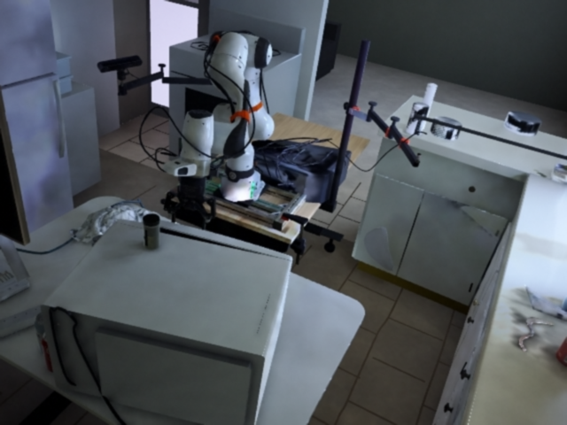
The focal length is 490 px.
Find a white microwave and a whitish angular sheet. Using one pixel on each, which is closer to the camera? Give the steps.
White microwave: at (145, 320), depth ≈ 111.8 cm
Whitish angular sheet: at (537, 304), depth ≈ 149.8 cm
Comparison: 111.8 < 149.8
Closer: white microwave
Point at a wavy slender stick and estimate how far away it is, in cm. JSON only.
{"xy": [535, 321], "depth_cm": 143.3}
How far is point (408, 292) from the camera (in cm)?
296.6
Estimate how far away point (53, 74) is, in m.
2.362
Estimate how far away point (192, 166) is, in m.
1.370
